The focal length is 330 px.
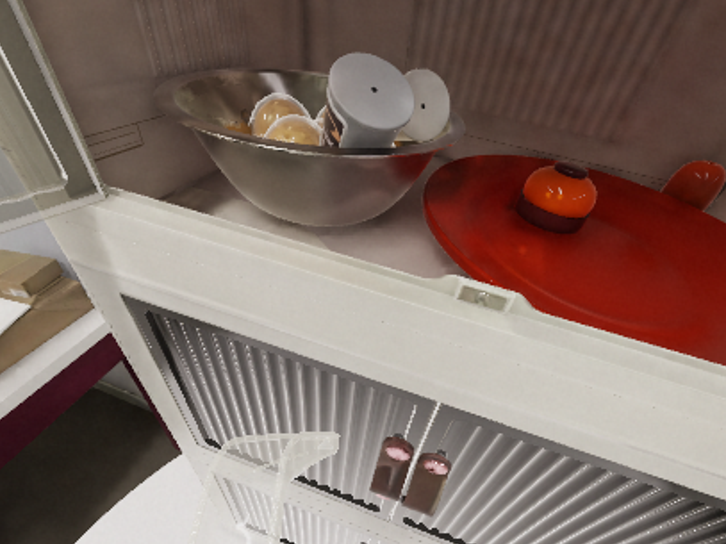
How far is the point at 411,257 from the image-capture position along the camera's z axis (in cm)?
22.2

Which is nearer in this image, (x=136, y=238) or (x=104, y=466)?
(x=136, y=238)

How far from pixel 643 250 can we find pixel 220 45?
370mm

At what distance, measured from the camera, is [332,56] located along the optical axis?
0.363 meters

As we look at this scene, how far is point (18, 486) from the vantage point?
1.218 meters

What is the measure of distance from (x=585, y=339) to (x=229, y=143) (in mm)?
187

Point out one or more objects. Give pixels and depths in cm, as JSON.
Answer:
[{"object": "small carton", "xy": [11, 270], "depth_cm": 75.5}, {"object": "metal bowl", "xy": [363, 181], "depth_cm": 18.7}, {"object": "long carton", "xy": [63, 313], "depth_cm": 78.5}, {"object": "clear jug", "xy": [238, 527], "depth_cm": 10.0}]

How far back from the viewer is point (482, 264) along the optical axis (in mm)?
180

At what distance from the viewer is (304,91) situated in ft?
0.979

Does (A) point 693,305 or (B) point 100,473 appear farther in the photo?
(B) point 100,473

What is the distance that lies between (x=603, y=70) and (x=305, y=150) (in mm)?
304

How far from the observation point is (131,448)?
4.341ft

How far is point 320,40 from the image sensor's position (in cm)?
35.4

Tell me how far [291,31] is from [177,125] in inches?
6.94

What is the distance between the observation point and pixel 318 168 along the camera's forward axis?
0.174 metres

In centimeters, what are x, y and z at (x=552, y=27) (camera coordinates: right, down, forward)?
(16.9, -21.6, 28.2)

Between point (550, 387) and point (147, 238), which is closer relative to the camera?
point (550, 387)

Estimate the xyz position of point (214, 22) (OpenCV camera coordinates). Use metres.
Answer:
(-0.107, -0.184, 0.256)
